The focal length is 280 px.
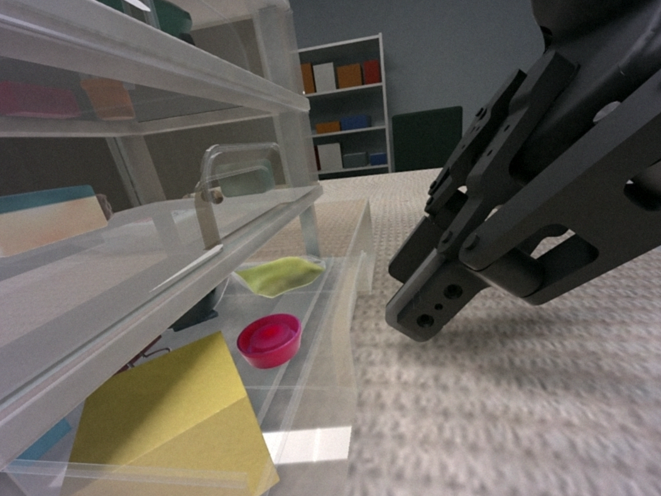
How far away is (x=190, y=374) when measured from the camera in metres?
0.08

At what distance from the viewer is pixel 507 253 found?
2.66 inches

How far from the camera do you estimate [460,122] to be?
1.57 meters

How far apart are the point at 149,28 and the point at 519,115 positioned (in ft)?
0.34

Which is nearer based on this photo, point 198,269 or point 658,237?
point 658,237

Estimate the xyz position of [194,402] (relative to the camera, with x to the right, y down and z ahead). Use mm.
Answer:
(-33, 38, 72)

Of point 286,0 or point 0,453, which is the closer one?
point 0,453

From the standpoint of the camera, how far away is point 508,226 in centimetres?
6.2

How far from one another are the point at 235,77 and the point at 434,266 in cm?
10.2

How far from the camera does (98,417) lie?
0.241 feet

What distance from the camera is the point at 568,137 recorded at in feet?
0.23

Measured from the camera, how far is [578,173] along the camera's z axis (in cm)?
4.9

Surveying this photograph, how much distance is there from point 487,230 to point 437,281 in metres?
0.03

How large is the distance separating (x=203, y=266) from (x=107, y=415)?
4.1 centimetres

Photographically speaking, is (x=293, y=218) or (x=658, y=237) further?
(x=293, y=218)

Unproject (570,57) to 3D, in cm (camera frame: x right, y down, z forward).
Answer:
(7.9, -6.2, 8.2)

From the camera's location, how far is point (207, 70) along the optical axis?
9.2cm
